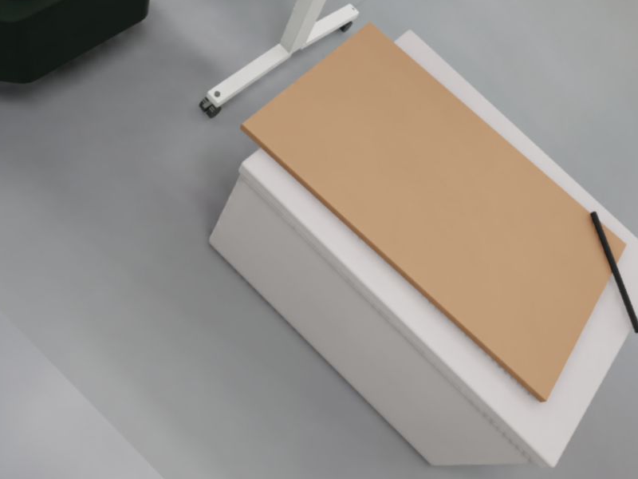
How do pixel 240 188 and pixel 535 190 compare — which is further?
pixel 535 190

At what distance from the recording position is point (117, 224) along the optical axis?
4.114 ft

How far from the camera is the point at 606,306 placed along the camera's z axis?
1136mm

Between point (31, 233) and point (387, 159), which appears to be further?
point (31, 233)

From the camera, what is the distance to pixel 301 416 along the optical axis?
4.080 ft

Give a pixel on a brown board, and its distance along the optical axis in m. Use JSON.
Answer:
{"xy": [361, 162], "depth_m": 1.047}

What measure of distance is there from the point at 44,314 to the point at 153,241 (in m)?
0.279

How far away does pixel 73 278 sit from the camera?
117.8cm

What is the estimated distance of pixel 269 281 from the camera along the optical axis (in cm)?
122.8

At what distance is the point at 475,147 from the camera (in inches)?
45.86

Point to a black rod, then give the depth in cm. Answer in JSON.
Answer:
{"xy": [624, 296], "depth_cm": 112.6}

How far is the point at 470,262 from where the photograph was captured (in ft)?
3.419

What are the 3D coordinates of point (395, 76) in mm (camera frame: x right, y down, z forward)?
(163, -350, 1171)

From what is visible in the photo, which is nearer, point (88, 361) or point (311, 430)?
point (88, 361)

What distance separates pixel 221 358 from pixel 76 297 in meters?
0.341

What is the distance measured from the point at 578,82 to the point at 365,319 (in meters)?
1.498

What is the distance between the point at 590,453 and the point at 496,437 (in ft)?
2.024

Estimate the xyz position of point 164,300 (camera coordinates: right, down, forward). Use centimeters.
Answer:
(-34.9, 13.8, 123.0)

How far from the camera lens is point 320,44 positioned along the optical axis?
5.488 feet

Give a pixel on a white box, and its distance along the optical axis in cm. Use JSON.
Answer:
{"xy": [425, 406], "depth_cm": 113.1}
